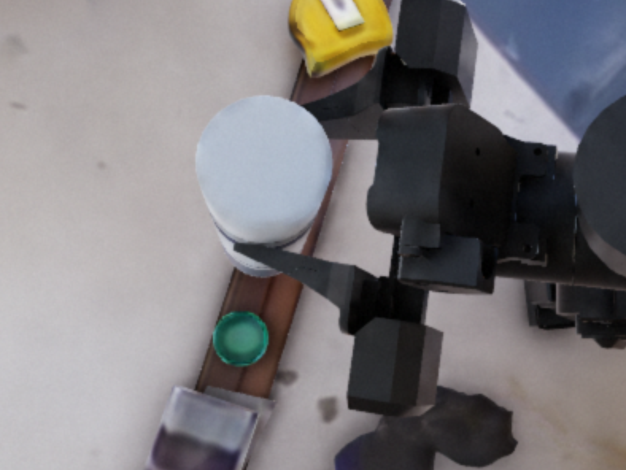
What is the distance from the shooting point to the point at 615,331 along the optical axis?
19.21 inches

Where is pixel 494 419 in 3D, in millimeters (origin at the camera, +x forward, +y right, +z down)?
(577, 124, 126)

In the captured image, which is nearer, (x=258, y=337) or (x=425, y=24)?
(x=425, y=24)

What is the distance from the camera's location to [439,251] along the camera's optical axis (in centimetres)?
30.1

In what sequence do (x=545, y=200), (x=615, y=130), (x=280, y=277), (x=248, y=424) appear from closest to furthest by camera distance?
1. (x=615, y=130)
2. (x=545, y=200)
3. (x=248, y=424)
4. (x=280, y=277)

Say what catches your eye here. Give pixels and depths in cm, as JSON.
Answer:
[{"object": "yellow tape measure", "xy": [345, 24], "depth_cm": 60.4}, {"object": "green bottle cap", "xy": [229, 339], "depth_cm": 59.4}]

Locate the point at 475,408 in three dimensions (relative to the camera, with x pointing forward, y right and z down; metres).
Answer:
(0.579, 0.111, 0.119)

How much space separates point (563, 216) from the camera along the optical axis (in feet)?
1.099

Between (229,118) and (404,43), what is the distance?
0.277ft

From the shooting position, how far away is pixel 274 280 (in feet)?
1.987

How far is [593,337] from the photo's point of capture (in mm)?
499

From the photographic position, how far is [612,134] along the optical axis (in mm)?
263

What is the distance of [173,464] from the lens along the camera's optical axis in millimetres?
555

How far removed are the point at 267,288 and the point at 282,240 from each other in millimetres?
210

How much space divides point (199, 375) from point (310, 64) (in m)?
0.235

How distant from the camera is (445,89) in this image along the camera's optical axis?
38.4 centimetres

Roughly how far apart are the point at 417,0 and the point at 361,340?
15.1cm

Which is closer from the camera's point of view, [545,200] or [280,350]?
[545,200]
